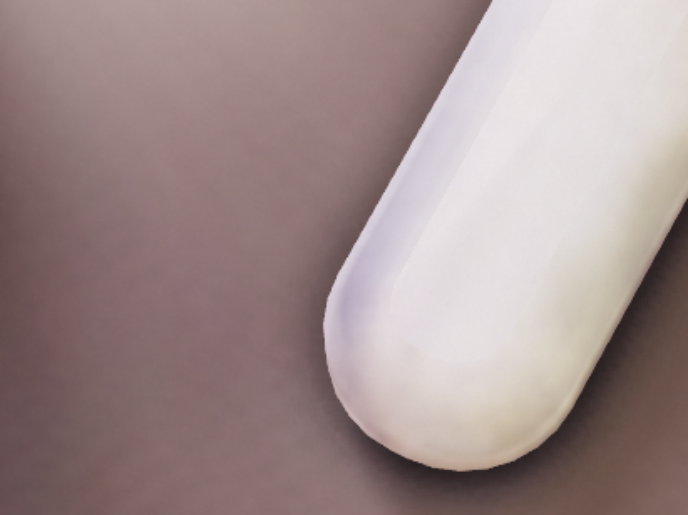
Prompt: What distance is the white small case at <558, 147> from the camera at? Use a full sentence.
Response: The picture puts the white small case at <558, 147> at a depth of 497 mm.

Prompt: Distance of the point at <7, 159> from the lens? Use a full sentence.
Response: In this image, the depth of the point at <7, 159> is roughly 518 mm.

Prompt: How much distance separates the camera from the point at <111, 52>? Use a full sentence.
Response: Seen from the camera, the point at <111, 52> lies at a depth of 521 mm.

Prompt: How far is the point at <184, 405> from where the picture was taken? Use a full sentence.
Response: The point at <184, 405> appears at a camera distance of 509 mm.

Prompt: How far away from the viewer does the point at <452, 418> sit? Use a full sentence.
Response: From where the picture was taken, the point at <452, 418> is about 491 mm away.

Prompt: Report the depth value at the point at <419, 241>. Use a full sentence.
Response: The point at <419, 241> lies at roughly 494 mm from the camera.

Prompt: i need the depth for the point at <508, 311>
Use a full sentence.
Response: The picture puts the point at <508, 311> at a depth of 492 mm.

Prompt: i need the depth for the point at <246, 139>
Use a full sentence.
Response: Seen from the camera, the point at <246, 139> lies at a depth of 517 mm.

